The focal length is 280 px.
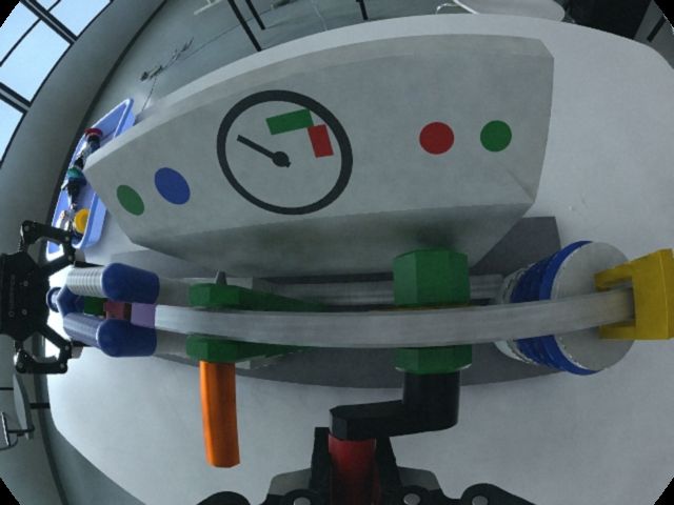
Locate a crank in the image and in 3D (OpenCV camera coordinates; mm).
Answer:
[345, 444], at (3, 63, 76)

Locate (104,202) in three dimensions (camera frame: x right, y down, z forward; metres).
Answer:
(-0.105, -0.023, 0.094)

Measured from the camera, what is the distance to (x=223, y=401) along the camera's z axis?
3.23 inches

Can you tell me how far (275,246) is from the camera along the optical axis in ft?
0.394

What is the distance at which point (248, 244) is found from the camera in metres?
0.117

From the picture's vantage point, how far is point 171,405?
210mm

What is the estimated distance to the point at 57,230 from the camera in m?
0.172

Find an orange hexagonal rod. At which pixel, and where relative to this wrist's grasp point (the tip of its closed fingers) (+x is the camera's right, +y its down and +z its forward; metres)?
(216, 404), offset (-0.047, -0.027, -0.017)

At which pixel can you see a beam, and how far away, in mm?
(354, 324), 75 mm

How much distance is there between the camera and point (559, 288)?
7.7 cm

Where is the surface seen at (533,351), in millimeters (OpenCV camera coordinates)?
(87, 44, 98)

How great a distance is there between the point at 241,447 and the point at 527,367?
0.224 m

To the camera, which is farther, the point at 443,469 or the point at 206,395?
the point at 443,469

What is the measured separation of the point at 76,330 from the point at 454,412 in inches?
7.82

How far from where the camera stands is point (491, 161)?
0.064 metres

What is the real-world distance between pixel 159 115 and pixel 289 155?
0.047m

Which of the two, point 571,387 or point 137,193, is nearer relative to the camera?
point 137,193

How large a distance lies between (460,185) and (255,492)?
267 mm

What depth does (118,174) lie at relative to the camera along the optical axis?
82 millimetres

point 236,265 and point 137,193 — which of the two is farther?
point 236,265
